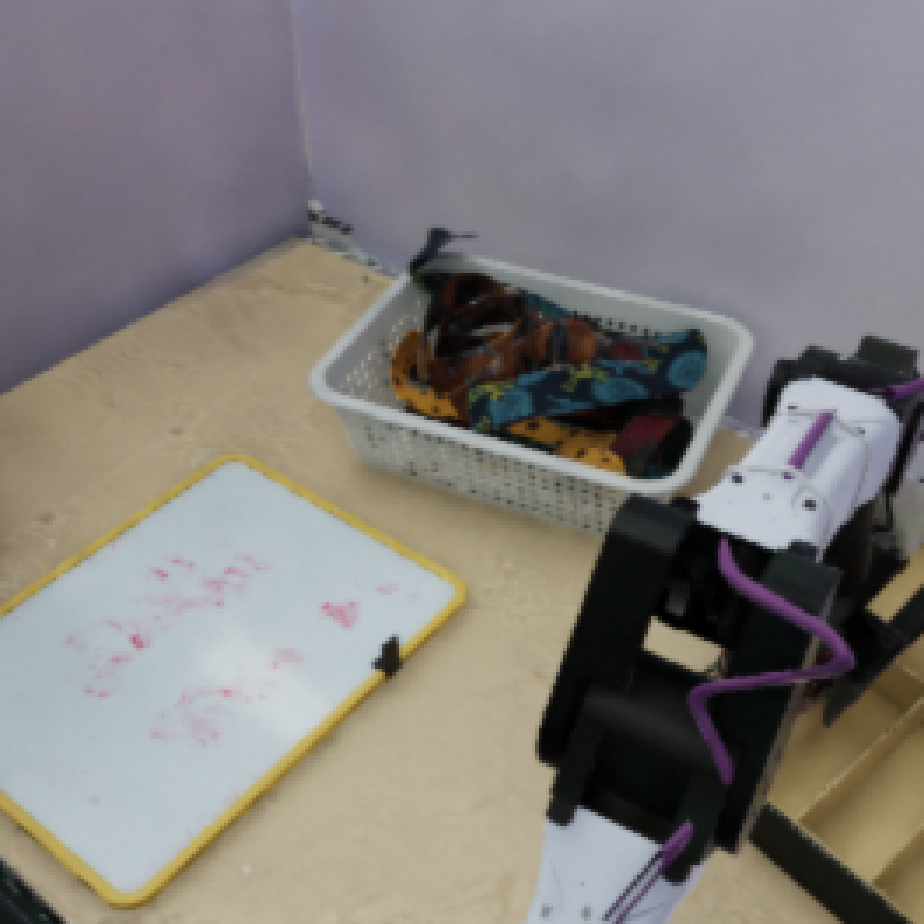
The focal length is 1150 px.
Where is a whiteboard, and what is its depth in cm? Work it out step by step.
Position in the image: (281, 589)
Opposite edges: (0, 811), (328, 503)
Apparent span = √((328 − 0)² + (811 − 503)²) = 450 px
Real span ≈ 35.8 cm
Depth = focal length × real span / apparent span = 1150 × 35.8 / 450 = 91.5 cm
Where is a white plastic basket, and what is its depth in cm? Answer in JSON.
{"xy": [330, 376], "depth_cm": 101.9}
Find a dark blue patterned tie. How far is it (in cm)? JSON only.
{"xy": [673, 372], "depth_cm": 104.2}
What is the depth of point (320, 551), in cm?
98.0
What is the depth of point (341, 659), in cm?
89.3
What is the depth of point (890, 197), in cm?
93.6
